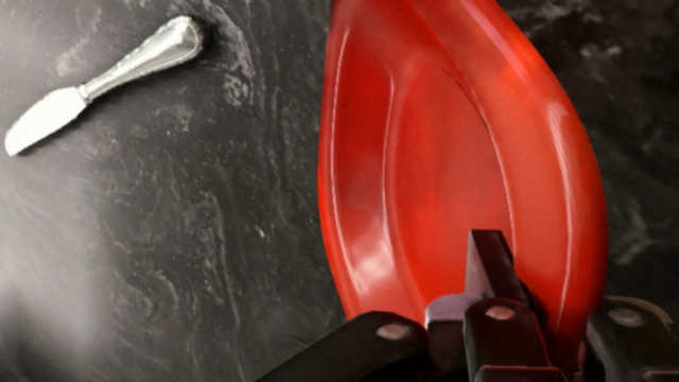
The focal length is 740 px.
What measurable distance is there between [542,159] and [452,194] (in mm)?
74

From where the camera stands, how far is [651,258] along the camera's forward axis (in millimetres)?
291

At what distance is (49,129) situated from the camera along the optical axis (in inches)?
18.73

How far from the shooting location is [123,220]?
48.1 centimetres

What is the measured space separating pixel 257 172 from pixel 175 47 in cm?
7.7

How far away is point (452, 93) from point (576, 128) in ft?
0.239

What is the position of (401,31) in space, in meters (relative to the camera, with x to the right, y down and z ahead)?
(0.018, -0.045, 0.210)

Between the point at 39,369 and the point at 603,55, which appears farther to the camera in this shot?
the point at 39,369

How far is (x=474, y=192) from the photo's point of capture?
0.611 ft

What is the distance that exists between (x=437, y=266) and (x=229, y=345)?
28.6cm

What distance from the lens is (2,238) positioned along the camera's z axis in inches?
22.97

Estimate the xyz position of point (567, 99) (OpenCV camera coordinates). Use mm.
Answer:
(38, -15, 123)

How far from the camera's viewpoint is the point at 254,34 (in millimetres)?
356

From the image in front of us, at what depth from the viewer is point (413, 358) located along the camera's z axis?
0.113m

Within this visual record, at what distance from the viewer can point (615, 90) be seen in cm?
27.2

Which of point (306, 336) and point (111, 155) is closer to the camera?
point (306, 336)

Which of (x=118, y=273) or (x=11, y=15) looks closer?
(x=11, y=15)
